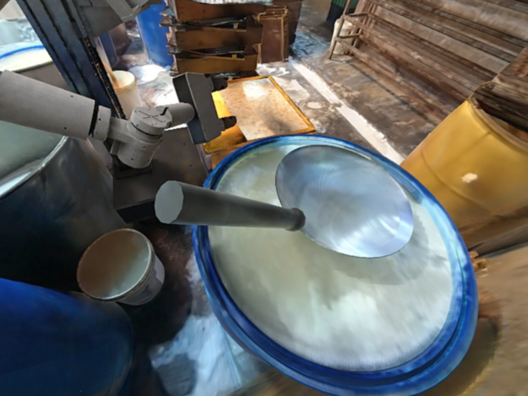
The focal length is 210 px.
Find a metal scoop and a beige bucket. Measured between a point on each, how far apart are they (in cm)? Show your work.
Metal scoop: at (308, 194), depth ≈ 51.4 cm
Beige bucket: at (102, 271), depth ≈ 92.2 cm
Offset in the image plane ≈ 83.5 cm
Depth offset = 92.2 - 51.4 = 40.8 cm
Straight-line distance = √(offset in the image plane² + depth offset²) = √(83.5² + 40.8²) = 92.9 cm
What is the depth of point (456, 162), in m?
0.938
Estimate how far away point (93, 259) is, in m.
0.949
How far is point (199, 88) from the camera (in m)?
0.566
